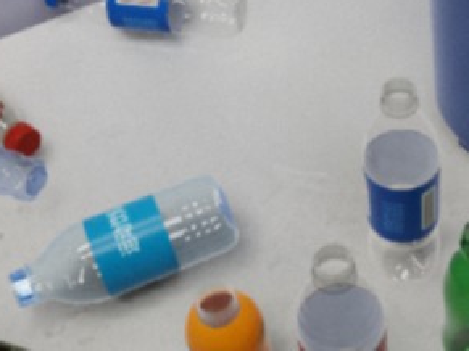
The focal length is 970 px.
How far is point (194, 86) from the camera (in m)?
1.063
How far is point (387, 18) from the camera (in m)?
1.116
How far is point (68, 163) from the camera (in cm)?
99.9
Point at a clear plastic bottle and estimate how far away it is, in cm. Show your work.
Position in the image: (337, 317)
Endpoints: (298, 297), (380, 297)
Size in pixels = 380 - 298 = 82 px
Physical size ≈ 5.6 cm
Distance from the camera = focal length × physical size / size in pixels = 970 × 5.6 / 82 = 66.2 cm
